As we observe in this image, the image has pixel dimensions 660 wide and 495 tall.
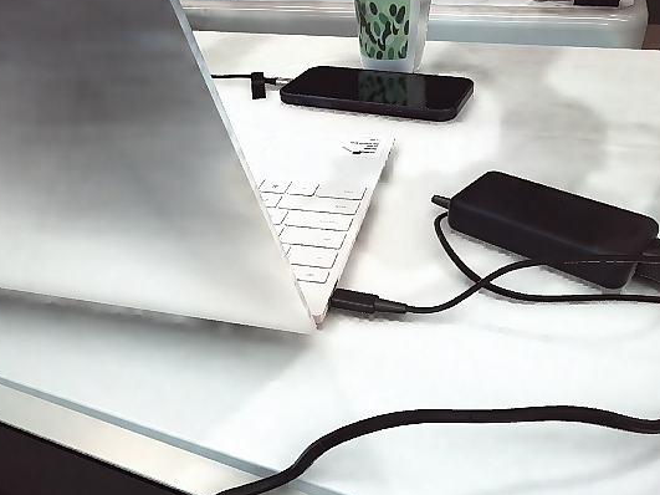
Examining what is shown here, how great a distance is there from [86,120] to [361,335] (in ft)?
0.517

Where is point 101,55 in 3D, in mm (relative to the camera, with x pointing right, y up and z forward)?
(-54, 45, 132)

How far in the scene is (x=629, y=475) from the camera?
0.657 ft

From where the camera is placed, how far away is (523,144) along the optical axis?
421 mm

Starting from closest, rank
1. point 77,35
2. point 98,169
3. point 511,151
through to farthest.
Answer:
point 77,35, point 98,169, point 511,151

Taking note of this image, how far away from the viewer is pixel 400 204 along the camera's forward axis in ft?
1.184

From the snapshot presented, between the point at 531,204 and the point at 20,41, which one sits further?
the point at 531,204

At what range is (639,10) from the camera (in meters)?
0.700

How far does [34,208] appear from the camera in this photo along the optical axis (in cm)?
21.0

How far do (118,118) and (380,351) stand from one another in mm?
156

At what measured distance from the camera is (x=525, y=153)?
1.342 ft

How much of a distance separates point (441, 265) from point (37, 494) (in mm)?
216

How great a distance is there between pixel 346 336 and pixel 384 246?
76 mm

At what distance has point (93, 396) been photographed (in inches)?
9.58

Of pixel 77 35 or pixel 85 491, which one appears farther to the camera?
pixel 85 491

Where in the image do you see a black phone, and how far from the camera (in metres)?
(398, 101), 0.477 metres

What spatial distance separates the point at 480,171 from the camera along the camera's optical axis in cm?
39.2

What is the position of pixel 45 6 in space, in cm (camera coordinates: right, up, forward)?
(-6.2, 5.3, 12.3)

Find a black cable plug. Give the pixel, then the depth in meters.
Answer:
[348,300], 0.273 meters
